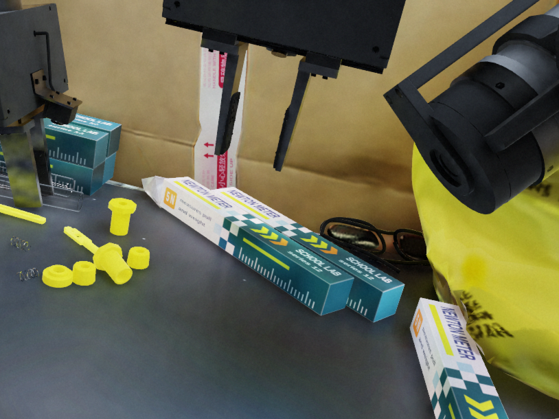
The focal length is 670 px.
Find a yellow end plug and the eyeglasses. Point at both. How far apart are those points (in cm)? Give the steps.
Yellow end plug: pixel (114, 265), depth ≈ 52.1 cm
Eyeglasses: pixel (342, 238), depth ≈ 67.6 cm
Gap in the image plane ≈ 20.3 cm
Depth gap = 67.6 - 52.1 = 15.5 cm
Total distance = sqrt(gap in the image plane^2 + depth gap^2) = sqrt(20.3^2 + 15.5^2) = 25.5 cm
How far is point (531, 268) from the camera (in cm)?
55.1
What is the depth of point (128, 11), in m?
0.67
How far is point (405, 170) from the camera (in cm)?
68.5
